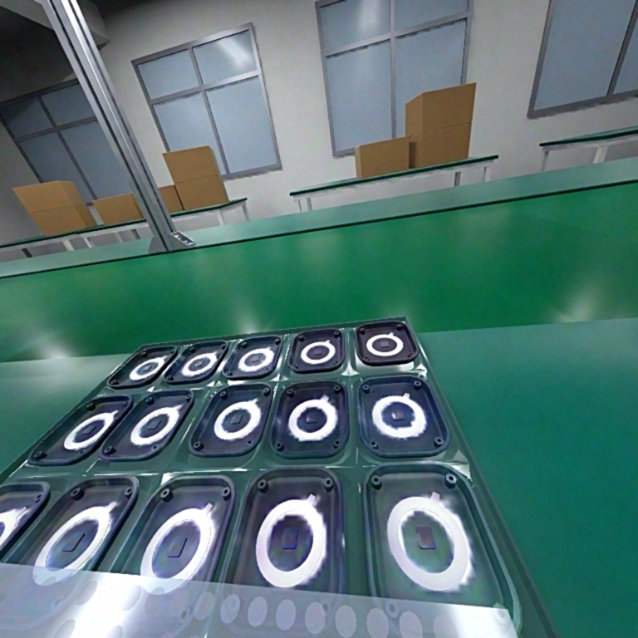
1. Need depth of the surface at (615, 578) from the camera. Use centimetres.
6.9 cm
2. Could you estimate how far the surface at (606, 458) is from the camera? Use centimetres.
9.4 cm
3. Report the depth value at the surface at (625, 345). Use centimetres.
13.8 cm
